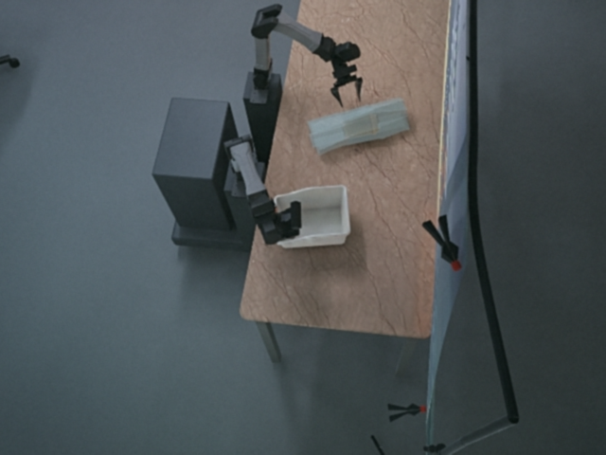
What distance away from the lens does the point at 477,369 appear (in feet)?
9.756

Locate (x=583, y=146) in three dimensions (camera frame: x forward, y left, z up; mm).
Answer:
(3436, -1484, 428)

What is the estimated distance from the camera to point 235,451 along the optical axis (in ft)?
9.464

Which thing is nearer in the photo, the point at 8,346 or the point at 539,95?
the point at 8,346

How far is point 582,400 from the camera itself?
2.887 metres

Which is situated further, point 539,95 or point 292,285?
point 539,95

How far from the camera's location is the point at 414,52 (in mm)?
2836

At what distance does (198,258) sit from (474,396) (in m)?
1.471

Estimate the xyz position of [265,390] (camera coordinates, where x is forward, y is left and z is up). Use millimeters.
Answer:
(2991, 170, -738)

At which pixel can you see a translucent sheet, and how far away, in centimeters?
(341,134), 258.7 centimeters

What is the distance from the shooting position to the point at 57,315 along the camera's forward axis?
320.4cm

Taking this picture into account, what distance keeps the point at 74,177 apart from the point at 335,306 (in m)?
1.854

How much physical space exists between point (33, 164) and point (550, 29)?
300.6 centimetres

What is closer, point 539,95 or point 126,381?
point 126,381

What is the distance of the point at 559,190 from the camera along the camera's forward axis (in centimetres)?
333.6

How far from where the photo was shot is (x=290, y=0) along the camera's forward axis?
3982mm

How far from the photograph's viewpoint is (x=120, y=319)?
3175 millimetres

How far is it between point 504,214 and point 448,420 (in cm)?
107.0
